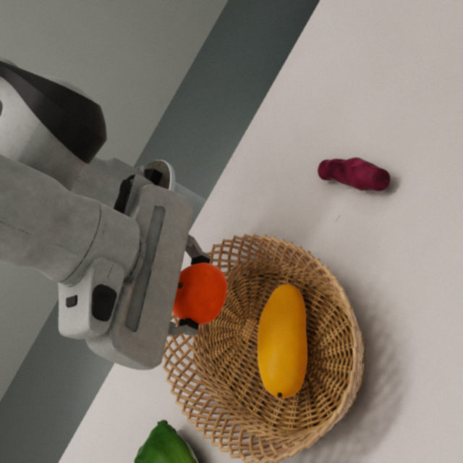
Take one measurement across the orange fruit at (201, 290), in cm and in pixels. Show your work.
True size ≈ 6.8 cm
Edge pixels: (195, 321), (207, 263)
Size in the image = √((207 − 195)² + (321 − 263)²) = 59 px
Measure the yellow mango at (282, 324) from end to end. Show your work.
True size ≈ 12.5 cm
Edge pixels: (282, 285), (282, 397)
Size in the image = 397 − 285 = 112 px
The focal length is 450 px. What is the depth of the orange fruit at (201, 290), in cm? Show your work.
Depth = focal length × true size ÷ size in the image = 450 × 6.8 ÷ 59 = 51.9 cm
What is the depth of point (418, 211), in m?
0.471
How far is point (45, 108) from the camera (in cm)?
42.5
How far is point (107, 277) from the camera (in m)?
0.413
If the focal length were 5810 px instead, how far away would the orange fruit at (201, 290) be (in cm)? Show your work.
Depth = focal length × true size ÷ size in the image = 5810 × 6.8 ÷ 59 = 669.6 cm
